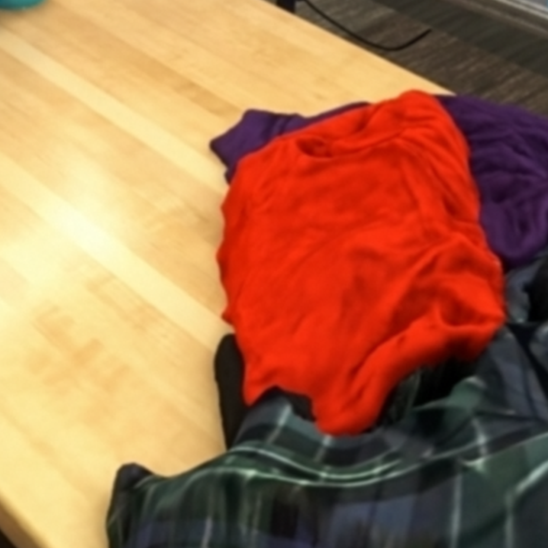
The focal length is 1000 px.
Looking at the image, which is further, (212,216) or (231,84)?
(231,84)

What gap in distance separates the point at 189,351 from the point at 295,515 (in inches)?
8.68

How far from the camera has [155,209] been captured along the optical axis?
0.806 meters

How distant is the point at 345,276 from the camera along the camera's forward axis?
0.628 meters

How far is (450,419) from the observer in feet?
1.726

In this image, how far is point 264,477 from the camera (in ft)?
1.662

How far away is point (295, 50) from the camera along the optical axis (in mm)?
1025

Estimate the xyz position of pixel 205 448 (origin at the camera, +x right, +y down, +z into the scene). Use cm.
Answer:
(-4.3, 10.9, 62.6)

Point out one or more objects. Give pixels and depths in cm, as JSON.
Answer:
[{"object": "red cloth", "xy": [305, 284], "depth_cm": 63.5}]

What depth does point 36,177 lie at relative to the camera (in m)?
0.827

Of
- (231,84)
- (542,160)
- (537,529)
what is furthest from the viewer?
(231,84)

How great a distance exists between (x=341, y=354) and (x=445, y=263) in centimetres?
8.5

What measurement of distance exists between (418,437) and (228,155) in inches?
15.42

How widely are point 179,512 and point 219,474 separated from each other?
0.099 ft

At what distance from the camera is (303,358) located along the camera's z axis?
60.6 cm

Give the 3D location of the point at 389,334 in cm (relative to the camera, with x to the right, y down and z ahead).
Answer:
(6.8, 3.6, 60.4)

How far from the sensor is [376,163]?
693 mm

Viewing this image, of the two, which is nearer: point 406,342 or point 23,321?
point 406,342
